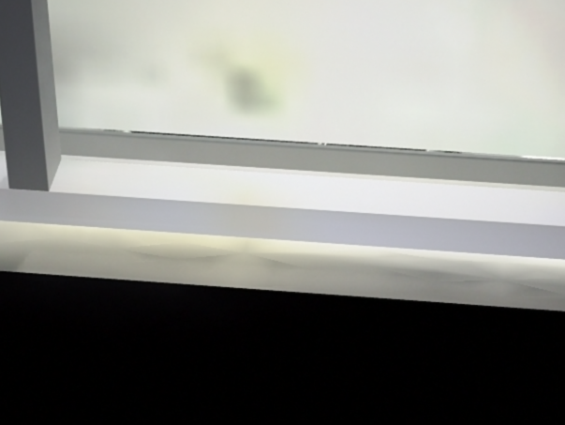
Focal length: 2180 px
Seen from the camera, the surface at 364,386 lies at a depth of two hundred forty-one centimetres.
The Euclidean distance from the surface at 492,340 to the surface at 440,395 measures ten centimetres.
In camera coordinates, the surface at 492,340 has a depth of two hundred thirty-five centimetres.
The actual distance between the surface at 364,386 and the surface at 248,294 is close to seventeen centimetres.
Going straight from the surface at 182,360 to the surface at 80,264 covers sixteen centimetres.
